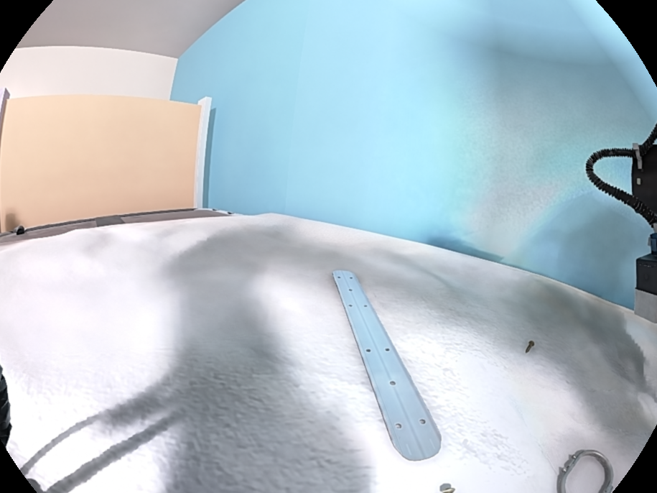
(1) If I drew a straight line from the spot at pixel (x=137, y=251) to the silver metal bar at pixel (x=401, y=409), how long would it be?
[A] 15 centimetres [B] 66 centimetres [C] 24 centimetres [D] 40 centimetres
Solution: D
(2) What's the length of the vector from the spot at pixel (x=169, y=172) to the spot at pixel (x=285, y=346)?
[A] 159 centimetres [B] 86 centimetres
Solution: B
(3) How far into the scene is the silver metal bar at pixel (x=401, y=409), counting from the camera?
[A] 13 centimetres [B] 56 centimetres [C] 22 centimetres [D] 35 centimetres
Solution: A
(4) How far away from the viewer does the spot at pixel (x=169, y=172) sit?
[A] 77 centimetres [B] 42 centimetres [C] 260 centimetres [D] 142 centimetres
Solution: A
